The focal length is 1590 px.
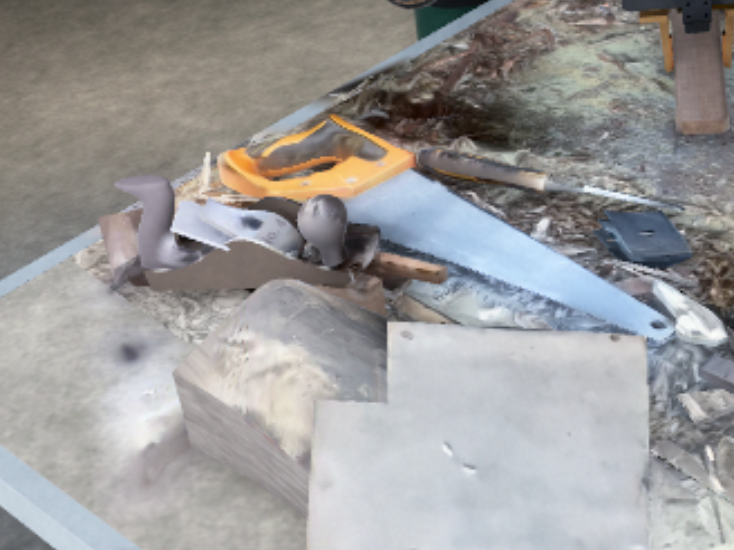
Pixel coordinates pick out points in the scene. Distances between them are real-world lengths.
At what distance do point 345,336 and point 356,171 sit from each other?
31.8cm

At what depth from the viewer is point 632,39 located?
1.741 meters

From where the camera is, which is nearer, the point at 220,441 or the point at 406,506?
the point at 406,506

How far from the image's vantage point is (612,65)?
5.553ft

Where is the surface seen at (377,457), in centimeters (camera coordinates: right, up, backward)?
(0.7, -12.9, -112.0)

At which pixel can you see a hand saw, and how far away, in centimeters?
(388, 186), 151.3 centimeters

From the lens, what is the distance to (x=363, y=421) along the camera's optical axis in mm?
1145

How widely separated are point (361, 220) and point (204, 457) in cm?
31.6

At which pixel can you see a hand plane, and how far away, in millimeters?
(312, 247), 1368 millimeters

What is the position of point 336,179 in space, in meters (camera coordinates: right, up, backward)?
(-0.029, 0.091, -1.515)

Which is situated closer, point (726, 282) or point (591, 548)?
point (591, 548)

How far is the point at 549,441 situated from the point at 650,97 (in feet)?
1.979

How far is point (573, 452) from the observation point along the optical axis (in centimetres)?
113.2

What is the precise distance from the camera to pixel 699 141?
155.4 centimetres

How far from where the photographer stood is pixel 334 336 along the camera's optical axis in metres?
1.237

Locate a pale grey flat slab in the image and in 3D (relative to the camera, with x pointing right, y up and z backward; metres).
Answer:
(488, 508), at (0.083, -0.160, -1.090)

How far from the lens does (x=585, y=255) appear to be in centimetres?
140.8

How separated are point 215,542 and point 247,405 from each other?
10.4cm

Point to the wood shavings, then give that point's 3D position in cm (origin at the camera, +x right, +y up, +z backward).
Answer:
(468, 72), at (11.0, 22.0, -172.8)

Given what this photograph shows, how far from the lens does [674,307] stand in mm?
1298

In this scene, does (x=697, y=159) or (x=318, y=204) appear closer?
(x=318, y=204)
